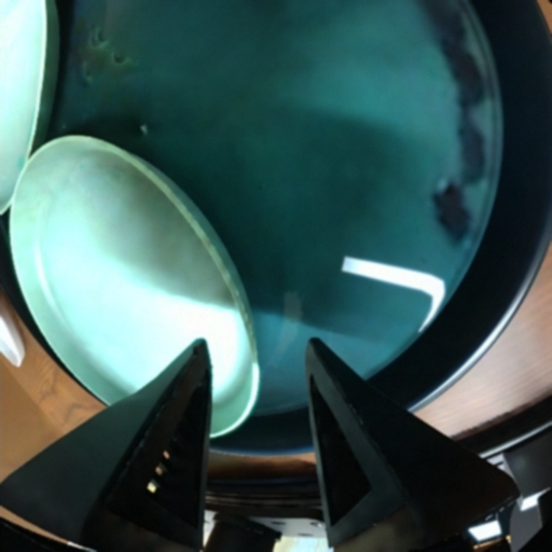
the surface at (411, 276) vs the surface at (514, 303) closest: surface at (514, 303)
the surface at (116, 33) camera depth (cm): 7.4
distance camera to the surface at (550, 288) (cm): 7.9
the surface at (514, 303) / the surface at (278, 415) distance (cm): 13.1
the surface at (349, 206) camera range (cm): 8.8
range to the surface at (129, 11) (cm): 6.8
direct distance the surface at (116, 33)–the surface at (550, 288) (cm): 22.4
